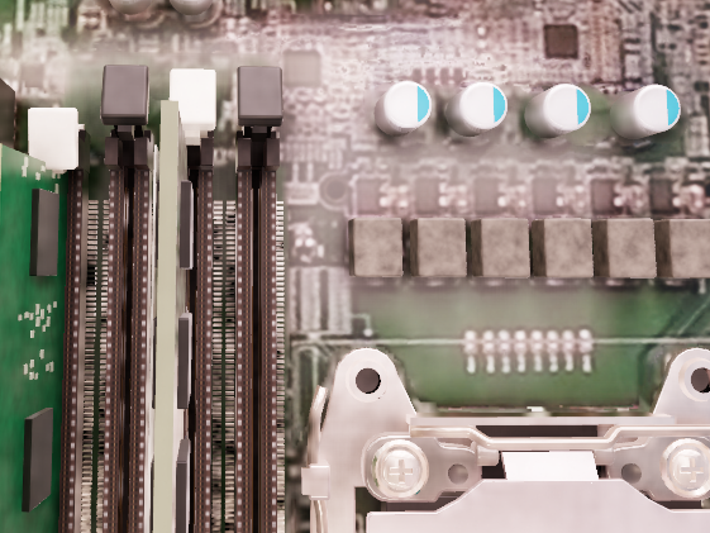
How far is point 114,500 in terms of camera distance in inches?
5.00

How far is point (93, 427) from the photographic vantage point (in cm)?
13.3

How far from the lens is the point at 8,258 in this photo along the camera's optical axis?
0.10 metres

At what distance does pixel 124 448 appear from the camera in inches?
5.19

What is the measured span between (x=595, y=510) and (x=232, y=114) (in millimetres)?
85

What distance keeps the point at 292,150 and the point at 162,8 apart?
0.110ft

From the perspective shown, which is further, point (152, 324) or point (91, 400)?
point (91, 400)

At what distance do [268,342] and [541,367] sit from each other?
1.85 inches

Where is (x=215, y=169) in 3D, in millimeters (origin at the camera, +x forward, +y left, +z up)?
(137, 24, 17)

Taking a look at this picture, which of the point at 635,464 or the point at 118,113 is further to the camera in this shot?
the point at 635,464

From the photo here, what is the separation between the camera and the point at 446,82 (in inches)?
5.66

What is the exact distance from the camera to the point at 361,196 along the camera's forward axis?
141 millimetres

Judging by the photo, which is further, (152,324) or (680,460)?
(680,460)

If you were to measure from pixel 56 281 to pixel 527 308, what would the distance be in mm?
78

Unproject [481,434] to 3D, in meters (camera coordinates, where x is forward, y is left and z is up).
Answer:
(0.137, -0.019, -0.026)

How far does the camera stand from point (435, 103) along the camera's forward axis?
0.14m

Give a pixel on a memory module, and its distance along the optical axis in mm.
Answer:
[176,508], 82 mm

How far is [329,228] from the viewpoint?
0.14m
